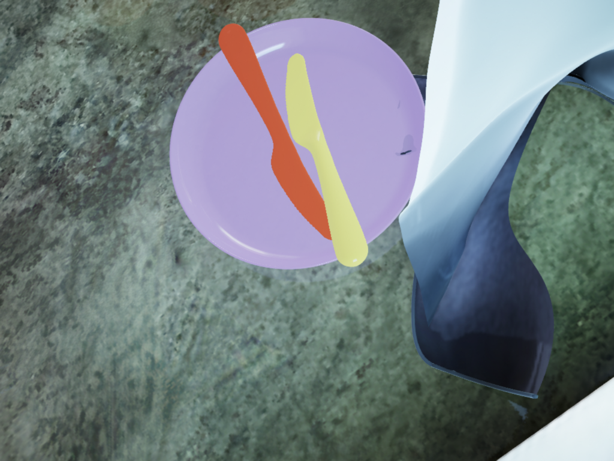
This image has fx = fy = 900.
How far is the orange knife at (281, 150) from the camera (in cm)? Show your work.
Actual size ≈ 16.6 cm
Edges: (224, 26), (320, 233)
Size in pixels = sqrt((320 - 224)^2 + (233 - 26)^2) = 228 px
Depth = focal length * actual size / size in pixels = 900 * 16.6 / 228 = 65.5 cm
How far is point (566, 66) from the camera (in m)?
0.393
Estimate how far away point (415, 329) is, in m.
0.593
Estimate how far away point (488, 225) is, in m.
0.578
